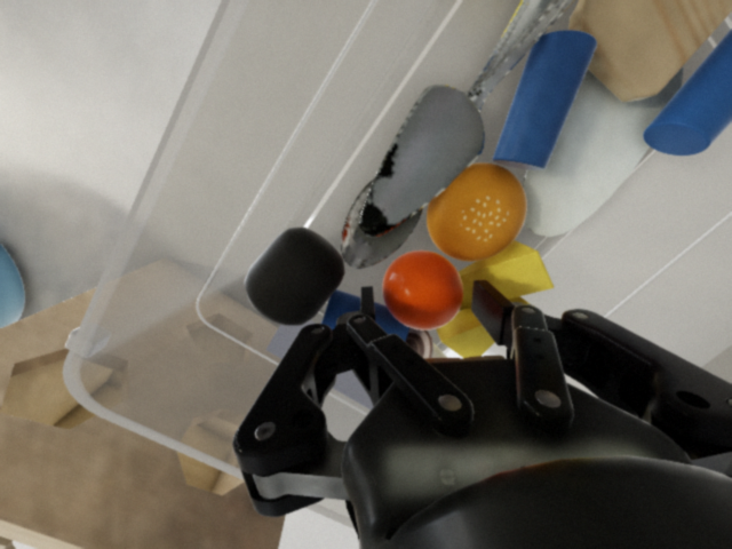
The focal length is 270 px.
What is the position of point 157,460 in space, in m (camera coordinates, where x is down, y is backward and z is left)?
(0.074, -0.107, 0.083)

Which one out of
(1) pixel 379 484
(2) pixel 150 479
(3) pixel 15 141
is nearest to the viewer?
(1) pixel 379 484

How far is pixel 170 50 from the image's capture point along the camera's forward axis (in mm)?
153

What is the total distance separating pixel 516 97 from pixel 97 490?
0.804 ft

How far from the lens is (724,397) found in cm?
7.2

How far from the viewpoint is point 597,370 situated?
0.112 meters

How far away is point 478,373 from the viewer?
89mm

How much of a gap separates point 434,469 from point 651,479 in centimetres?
3.9

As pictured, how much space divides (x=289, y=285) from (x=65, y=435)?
97 mm

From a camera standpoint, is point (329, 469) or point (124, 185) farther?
point (124, 185)

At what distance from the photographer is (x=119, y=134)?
0.168m

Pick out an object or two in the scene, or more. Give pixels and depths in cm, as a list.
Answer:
- toy bun (485, 227): 16.3 cm
- blue cylinder (713, 104): 13.2 cm
- cake server (414, 160): 15.2 cm
- orange ball (411, 297): 14.9 cm

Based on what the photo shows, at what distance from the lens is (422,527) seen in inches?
1.55

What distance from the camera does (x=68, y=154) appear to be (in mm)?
172

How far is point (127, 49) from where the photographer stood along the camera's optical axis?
153 mm

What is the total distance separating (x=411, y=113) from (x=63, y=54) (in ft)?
0.661

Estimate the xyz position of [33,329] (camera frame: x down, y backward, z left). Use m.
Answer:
(0.023, -0.113, 0.140)

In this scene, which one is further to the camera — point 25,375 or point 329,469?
point 25,375
